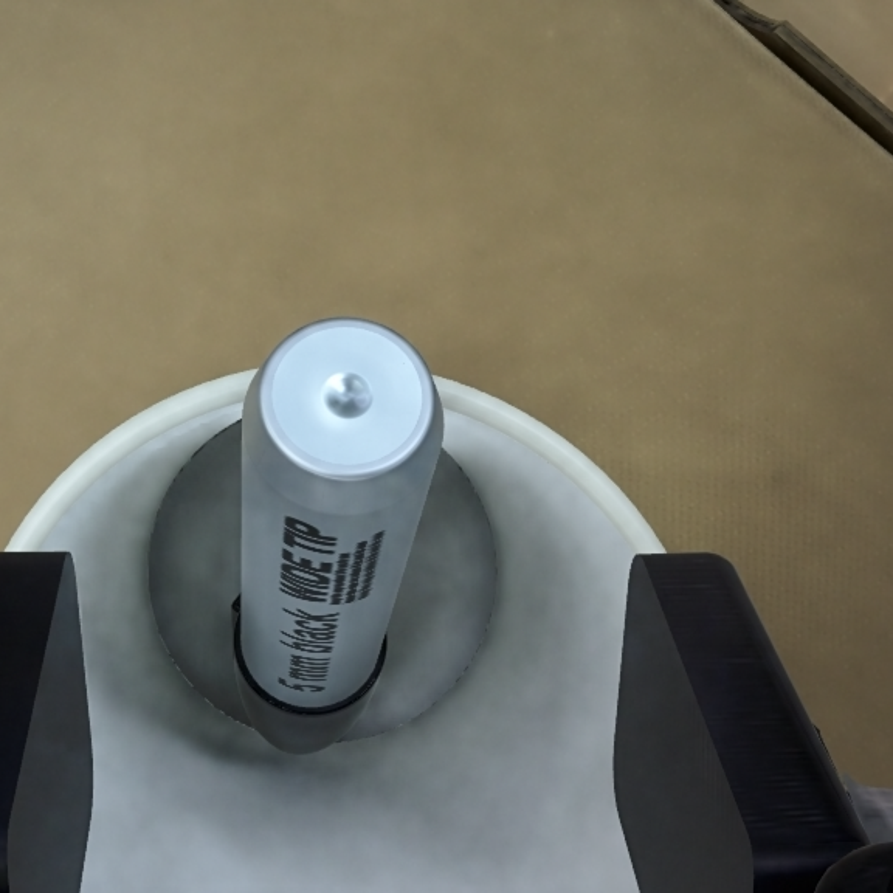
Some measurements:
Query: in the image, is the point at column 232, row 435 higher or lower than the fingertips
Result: higher
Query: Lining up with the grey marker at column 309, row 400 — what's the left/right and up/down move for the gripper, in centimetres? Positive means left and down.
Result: 0.3, -0.5
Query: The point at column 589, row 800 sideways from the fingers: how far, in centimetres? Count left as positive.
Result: -3.5
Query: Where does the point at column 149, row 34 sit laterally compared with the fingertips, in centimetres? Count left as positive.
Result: 3.1
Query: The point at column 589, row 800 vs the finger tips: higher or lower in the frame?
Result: lower
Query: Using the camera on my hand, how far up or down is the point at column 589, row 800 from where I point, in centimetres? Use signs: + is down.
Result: 6.8
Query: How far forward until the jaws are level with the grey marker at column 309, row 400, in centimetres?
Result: 4.2
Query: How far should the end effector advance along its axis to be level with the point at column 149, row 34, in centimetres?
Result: 18.7
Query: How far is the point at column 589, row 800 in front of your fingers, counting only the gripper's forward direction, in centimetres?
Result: 7.9
